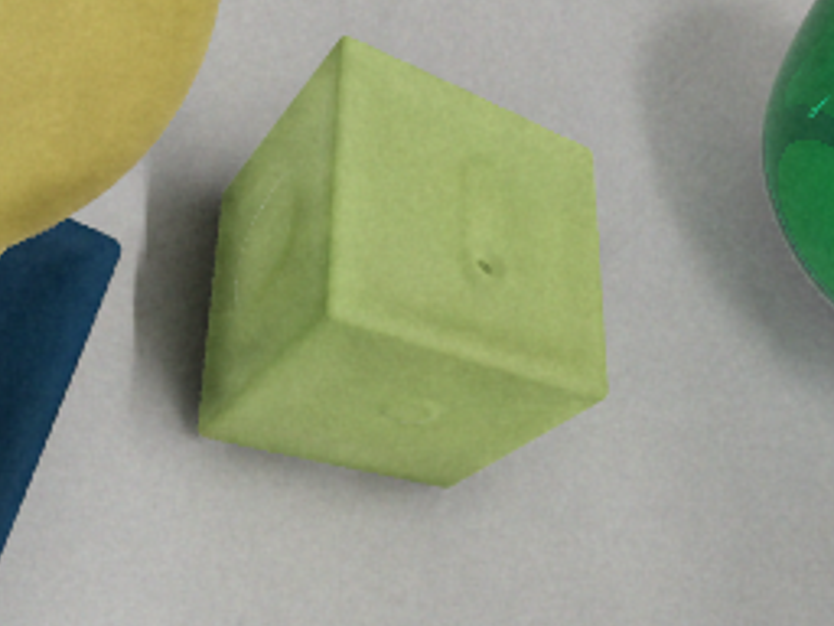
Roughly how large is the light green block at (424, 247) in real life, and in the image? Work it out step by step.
Real size ≈ 7.6 cm
Endpoints: (378, 475), (458, 84)
Size in pixels = √((458 − 378)² + (475 − 84)²) = 399 px
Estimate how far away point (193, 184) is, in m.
0.212
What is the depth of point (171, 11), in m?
0.070
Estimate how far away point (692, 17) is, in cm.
35.5
